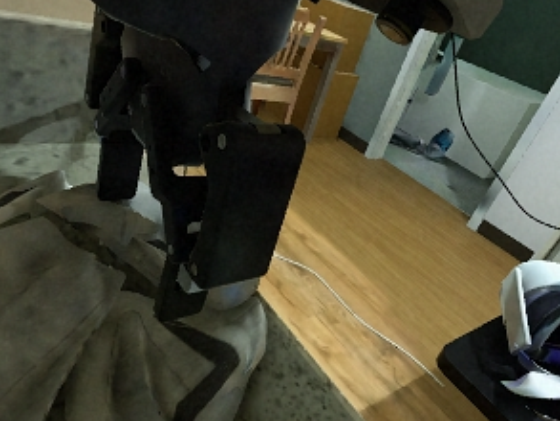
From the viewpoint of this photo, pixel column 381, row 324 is 1.6 m away.
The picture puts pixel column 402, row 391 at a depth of 1.4 m.
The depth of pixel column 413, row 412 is 1.3 m.
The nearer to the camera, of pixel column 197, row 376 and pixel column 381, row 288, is pixel column 197, row 376.
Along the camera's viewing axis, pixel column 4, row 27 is 0.3 m out.
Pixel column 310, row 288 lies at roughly 1.7 m from the camera.
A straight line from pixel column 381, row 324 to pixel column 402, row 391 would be 0.3 m long.
